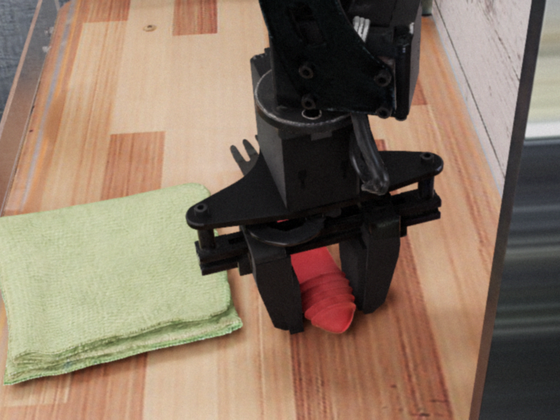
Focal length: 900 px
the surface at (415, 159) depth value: 35.3 cm
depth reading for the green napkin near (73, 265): 40.3 cm
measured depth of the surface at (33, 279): 39.5 cm
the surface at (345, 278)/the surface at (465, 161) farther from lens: the surface at (465, 161)
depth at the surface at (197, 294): 38.2 cm
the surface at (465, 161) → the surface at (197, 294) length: 16.6 cm
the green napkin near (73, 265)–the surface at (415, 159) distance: 16.1 cm
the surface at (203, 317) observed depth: 37.1 cm
